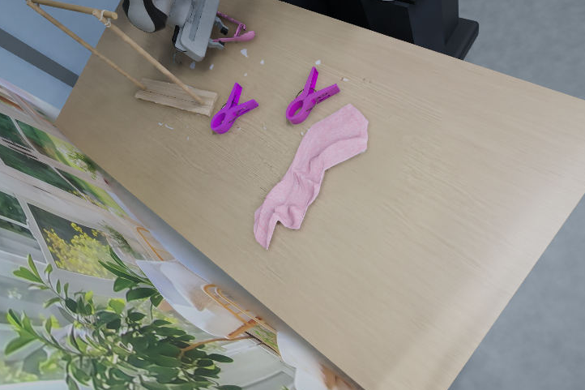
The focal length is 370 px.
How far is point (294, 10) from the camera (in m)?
1.040
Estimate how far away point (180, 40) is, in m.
1.011
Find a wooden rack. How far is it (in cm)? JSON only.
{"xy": [207, 100], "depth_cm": 109.4}
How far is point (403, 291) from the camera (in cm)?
78.8
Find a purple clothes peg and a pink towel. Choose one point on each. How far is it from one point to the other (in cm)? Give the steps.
Purple clothes peg: pixel (309, 102), depth ≈ 93.3 cm
Pink towel: pixel (350, 137), depth ≈ 89.7 cm
Gap in the image plane ≈ 13.9 cm
Depth gap = 93.3 − 89.7 = 3.6 cm
Straight-line distance = √(gap in the image plane² + depth gap²) = √(13.9² + 3.6²) = 14.4 cm
